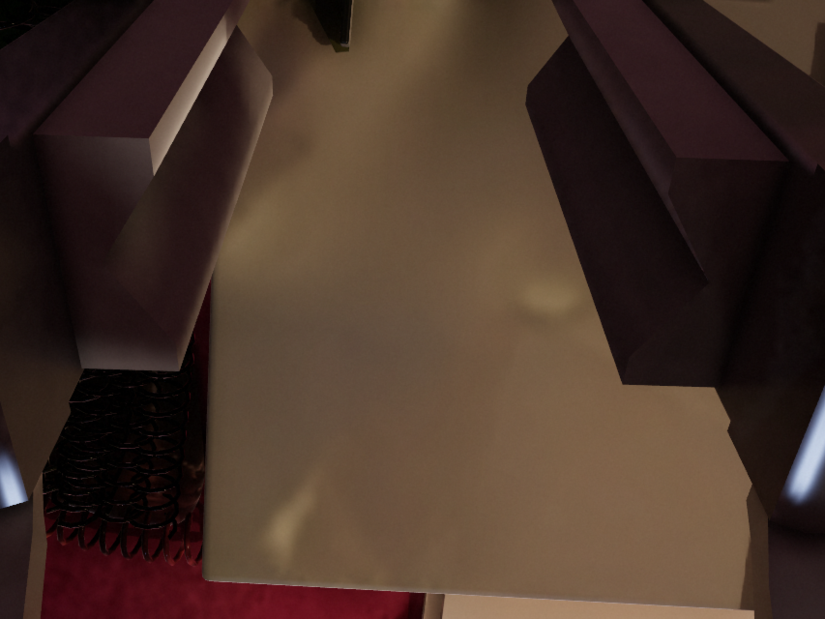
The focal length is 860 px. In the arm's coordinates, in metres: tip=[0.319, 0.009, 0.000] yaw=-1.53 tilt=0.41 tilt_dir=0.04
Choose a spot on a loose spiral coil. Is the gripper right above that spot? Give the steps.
Loose spiral coil: at (165, 415)
Where the gripper would land: (394, 73)
Offset right in the picture: about -0.057 m
Offset up in the picture: about -0.086 m
Picture right, in the arm's axes = (cos(yaw), sin(yaw)) = (cos(-1.53), sin(-1.53)) = (0.041, -0.999)
Picture up, in the arm's axes = (-sin(yaw), cos(yaw)) = (0.999, 0.041)
Move = offset right * picture right + offset up * picture up = -0.057 * (0.041, -0.999) + (-0.086) * (0.999, 0.041) = (-0.088, 0.053) m
Goal = tip + move = (0.319, 0.009) + (-0.088, 0.053) = (0.231, 0.062) m
Distance to move = sqrt((-0.088)^2 + 0.053^2) = 0.103 m
Lined up (within 0.02 m)? 0.103 >= 0.02, so no
